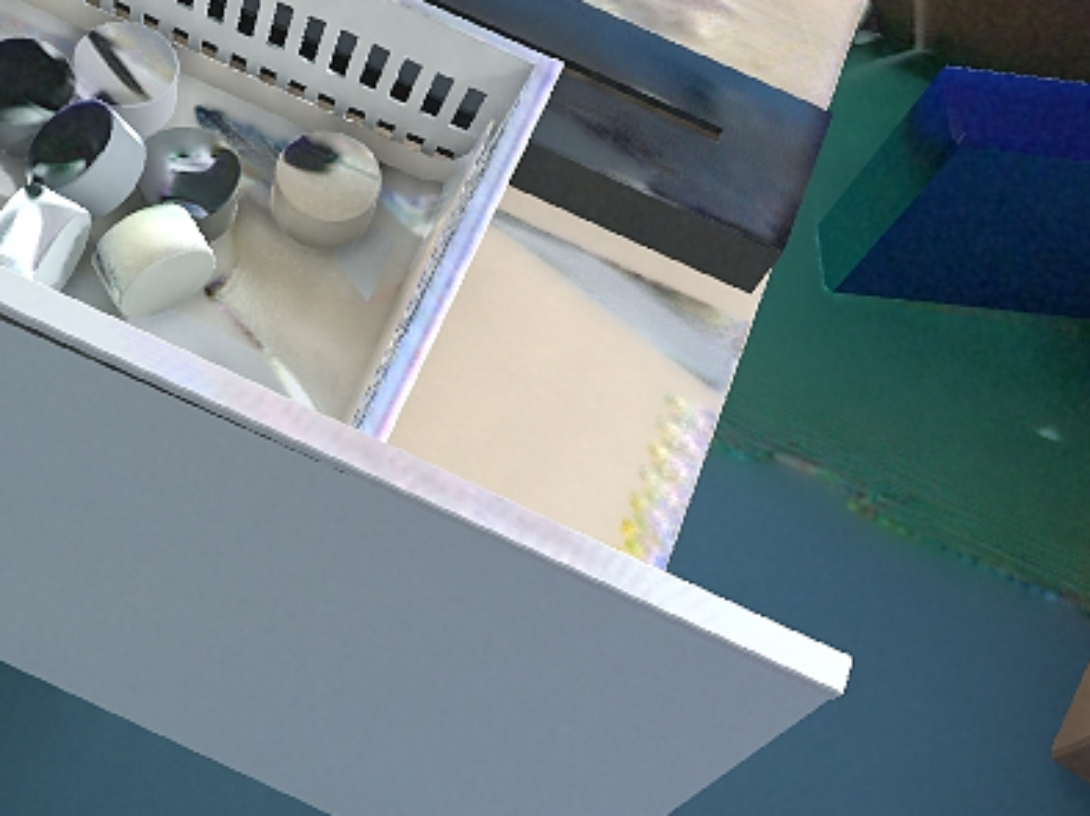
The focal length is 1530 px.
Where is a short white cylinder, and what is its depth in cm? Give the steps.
Position in the image: (189, 181)
Opposite edges: (146, 149), (237, 205)
Size in the image = √((237 - 146)² + (205 - 149)²) = 107 px
Physical size ≈ 5.3 cm
Distance = focal length · physical size / size in the image = 1530 · 5.3 / 107 = 75.8 cm
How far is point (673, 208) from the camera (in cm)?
78.6
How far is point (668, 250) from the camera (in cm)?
81.5
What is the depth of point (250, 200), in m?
0.794
